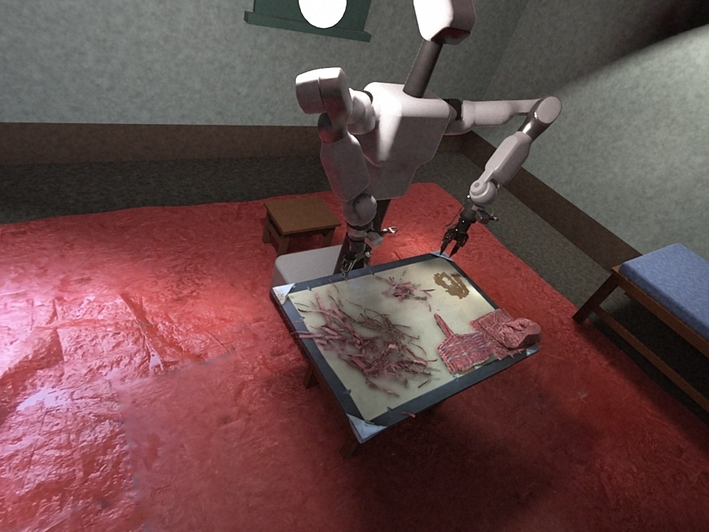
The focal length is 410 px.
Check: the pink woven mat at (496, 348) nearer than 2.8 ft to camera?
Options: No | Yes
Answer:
No
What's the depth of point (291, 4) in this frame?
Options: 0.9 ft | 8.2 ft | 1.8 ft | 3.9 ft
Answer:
8.2 ft
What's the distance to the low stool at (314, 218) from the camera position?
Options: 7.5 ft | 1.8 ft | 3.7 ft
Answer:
7.5 ft
